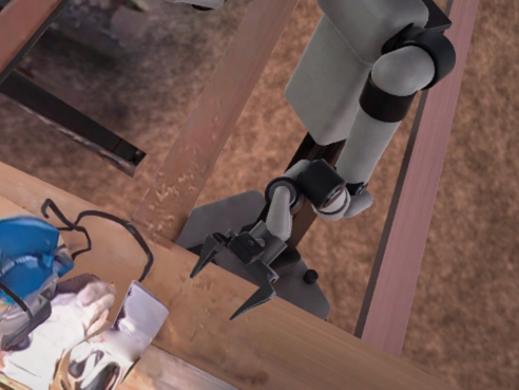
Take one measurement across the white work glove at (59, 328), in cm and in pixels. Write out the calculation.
True span ≈ 22.3 cm
Edges: (15, 383), (100, 279)
Span in pixels = √((100 − 15)² + (383 − 279)²) = 134 px
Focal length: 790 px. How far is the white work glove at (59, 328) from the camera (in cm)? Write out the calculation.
Depth = focal length × true span ÷ span in pixels = 790 × 22.3 ÷ 134 = 131.5 cm
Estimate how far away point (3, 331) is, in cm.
122.7
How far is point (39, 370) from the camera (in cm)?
123.8
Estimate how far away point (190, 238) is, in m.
2.38
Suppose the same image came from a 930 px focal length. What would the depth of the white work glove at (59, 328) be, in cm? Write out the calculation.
Depth = focal length × true span ÷ span in pixels = 930 × 22.3 ÷ 134 = 154.8 cm
